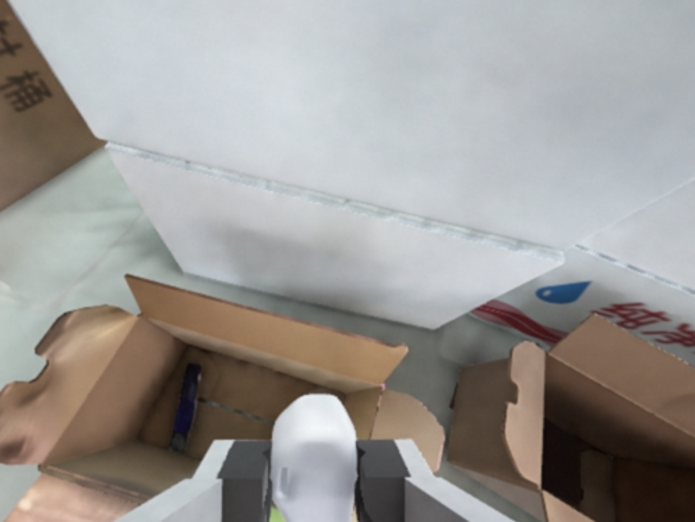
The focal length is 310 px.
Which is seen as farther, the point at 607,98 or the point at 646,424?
the point at 646,424

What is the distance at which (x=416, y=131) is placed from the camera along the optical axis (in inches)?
6.56

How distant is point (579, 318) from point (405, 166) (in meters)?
0.310

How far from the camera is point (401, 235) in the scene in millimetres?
243

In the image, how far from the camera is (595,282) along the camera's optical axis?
31.3 cm

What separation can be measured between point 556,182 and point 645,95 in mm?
53

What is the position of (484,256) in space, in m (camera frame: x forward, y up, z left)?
(0.252, 0.005, -0.104)

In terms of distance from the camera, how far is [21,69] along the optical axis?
314 millimetres

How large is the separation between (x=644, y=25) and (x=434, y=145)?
82mm

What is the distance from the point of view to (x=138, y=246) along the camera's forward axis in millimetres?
397

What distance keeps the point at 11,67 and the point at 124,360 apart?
0.351 meters

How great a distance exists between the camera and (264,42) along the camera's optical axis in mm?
135

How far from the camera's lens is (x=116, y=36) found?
0.140 metres

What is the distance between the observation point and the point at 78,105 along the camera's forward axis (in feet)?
0.589

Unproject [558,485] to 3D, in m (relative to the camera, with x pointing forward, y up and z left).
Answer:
(0.353, -0.234, -0.219)

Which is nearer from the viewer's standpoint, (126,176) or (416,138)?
(416,138)

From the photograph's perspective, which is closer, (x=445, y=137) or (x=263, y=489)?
(x=263, y=489)
